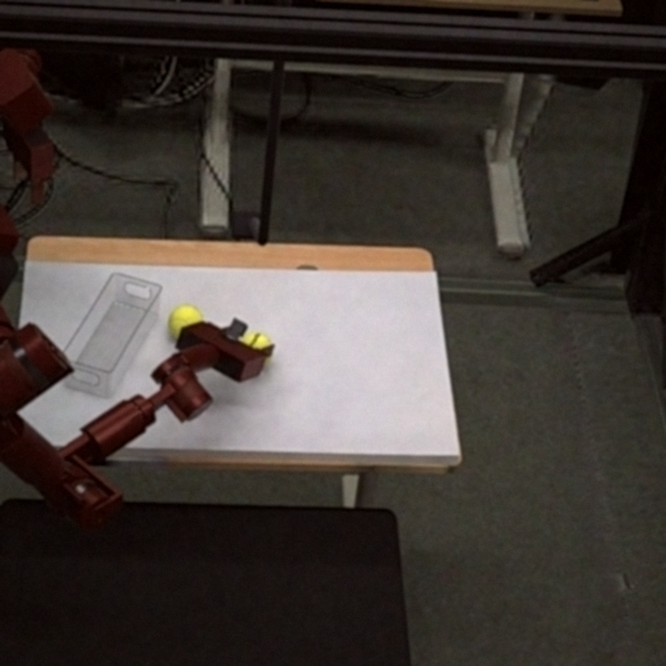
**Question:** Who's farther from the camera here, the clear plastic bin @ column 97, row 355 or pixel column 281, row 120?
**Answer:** Pixel column 281, row 120.

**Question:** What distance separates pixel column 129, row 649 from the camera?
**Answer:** 3.38 m.

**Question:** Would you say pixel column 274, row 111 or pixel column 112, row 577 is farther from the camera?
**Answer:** Pixel column 112, row 577.

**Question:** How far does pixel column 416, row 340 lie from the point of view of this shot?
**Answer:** 3.75 m.

